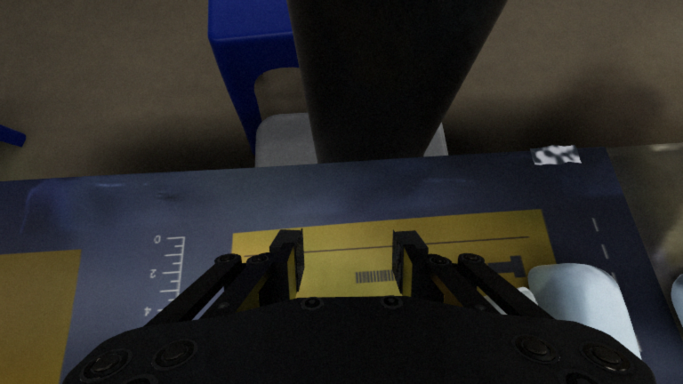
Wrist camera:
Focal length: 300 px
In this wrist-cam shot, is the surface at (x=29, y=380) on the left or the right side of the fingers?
left
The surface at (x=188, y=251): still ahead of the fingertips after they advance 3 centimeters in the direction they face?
Yep.
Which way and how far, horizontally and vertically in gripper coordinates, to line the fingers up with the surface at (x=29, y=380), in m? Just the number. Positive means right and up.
(-0.163, -0.081)
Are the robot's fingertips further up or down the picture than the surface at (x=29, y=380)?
Up.
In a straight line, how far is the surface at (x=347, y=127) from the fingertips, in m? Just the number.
0.127
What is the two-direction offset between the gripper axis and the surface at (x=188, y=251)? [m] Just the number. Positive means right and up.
(-0.092, -0.026)
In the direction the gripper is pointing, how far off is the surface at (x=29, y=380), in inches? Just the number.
0.7
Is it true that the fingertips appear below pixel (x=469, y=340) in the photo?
Nope.
